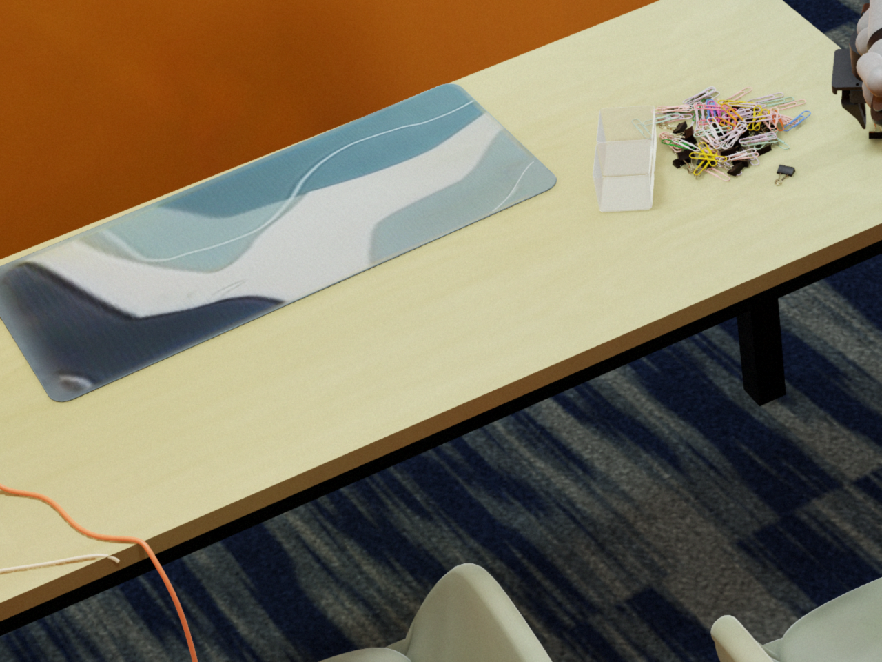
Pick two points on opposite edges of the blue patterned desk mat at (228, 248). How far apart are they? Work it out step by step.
Real span ≈ 68.9 cm
Edges: (15, 342), (504, 127)
Span in pixels = √((504 − 15)² + (342 − 127)²) = 534 px
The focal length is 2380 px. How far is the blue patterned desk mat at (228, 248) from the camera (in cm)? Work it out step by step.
Distance = focal length × real span ÷ span in pixels = 2380 × 68.9 ÷ 534 = 307.1 cm
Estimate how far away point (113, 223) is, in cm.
306.6
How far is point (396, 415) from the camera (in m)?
2.698
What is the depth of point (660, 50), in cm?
318.0
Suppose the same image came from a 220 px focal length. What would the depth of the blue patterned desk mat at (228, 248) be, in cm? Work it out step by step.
Distance = focal length × real span ÷ span in pixels = 220 × 68.9 ÷ 534 = 28.4 cm
